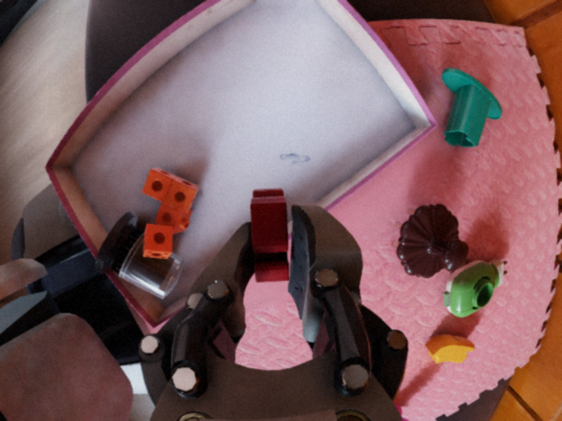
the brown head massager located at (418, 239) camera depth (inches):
7.0
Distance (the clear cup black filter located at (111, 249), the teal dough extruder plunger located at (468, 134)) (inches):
11.7
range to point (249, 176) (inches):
7.8
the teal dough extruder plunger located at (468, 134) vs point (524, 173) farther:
point (524, 173)
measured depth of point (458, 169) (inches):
7.8
